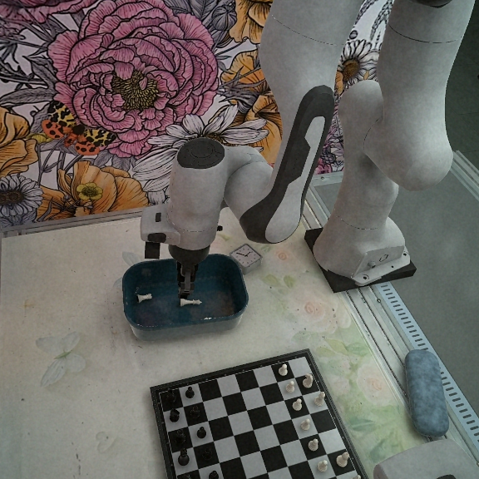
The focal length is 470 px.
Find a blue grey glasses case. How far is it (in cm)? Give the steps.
Pixel: (422, 367)
Opposite edges: (418, 349), (432, 437)
Apparent size = sqrt((432 - 418)**2 + (437 - 349)**2) = 89 px
Actual size ~ 16.1 cm
Distance = focal length * actual size / apparent size = 470 * 16.1 / 89 = 85.0 cm
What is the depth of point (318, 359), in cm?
92.2
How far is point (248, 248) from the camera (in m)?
1.076
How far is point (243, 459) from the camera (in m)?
0.769
